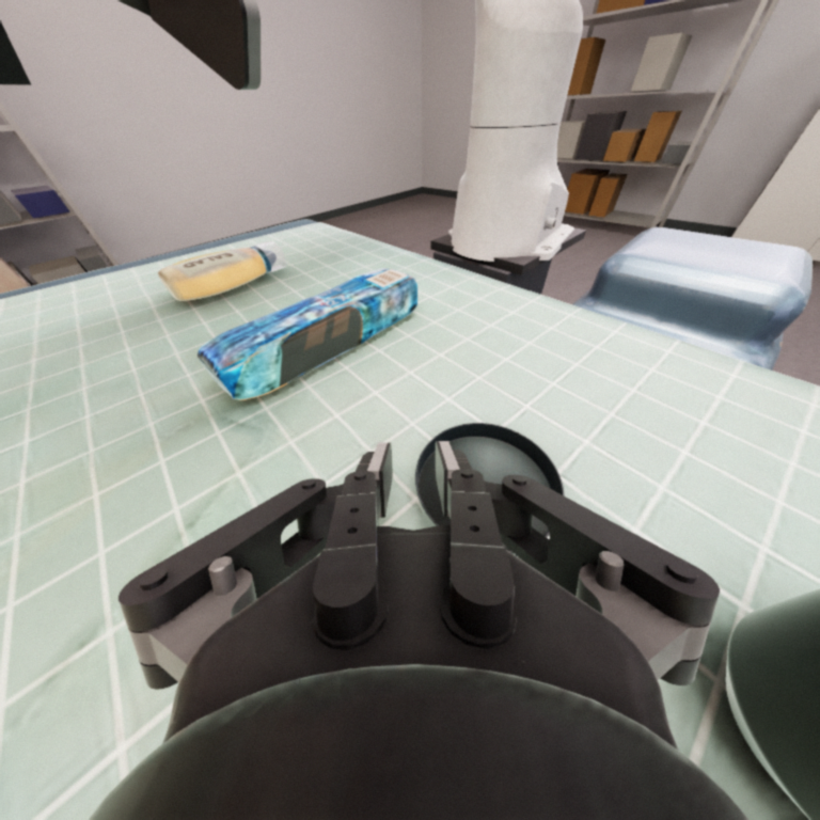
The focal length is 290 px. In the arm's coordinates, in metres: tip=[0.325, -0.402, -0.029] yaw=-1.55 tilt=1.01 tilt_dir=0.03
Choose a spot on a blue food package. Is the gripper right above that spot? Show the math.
Blue food package: pixel (326, 316)
Spot straight below the gripper: (415, 497)
Gap right in the picture ≈ -0.074 m
Gap up in the picture ≈ 0.149 m
Picture right, in the arm's axes = (cos(yaw), sin(yaw)) = (cos(-1.55), sin(-1.55)) = (0.021, -1.000)
Picture up, in the arm's axes = (-sin(yaw), cos(yaw)) = (1.000, 0.021)
Move = gap right × picture right + gap up × picture up = -0.074 × (0.021, -1.000) + 0.149 × (1.000, 0.021) = (0.147, 0.077) m
Goal = tip + move = (0.325, -0.402) + (0.147, 0.077) = (0.472, -0.325) m
Distance to move = √(0.147² + 0.077²) = 0.166 m
Lined up (within 0.02 m)? 0.166 ≥ 0.02, so no
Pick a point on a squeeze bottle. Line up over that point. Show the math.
Squeeze bottle: pixel (185, 280)
Spot straight below the gripper: (415, 497)
Gap right in the picture ≈ -0.273 m
Gap up in the picture ≈ 0.274 m
Picture right, in the arm's axes = (cos(yaw), sin(yaw)) = (cos(-1.55), sin(-1.55)) = (0.021, -1.000)
Picture up, in the arm's axes = (-sin(yaw), cos(yaw)) = (1.000, 0.021)
Move = gap right × picture right + gap up × picture up = -0.273 × (0.021, -1.000) + 0.274 × (1.000, 0.021) = (0.268, 0.279) m
Goal = tip + move = (0.325, -0.402) + (0.268, 0.279) = (0.593, -0.123) m
Distance to move = √(0.268² + 0.279²) = 0.387 m
Lined up to begin with (within 0.02 m)? 0.387 ≥ 0.02, so no
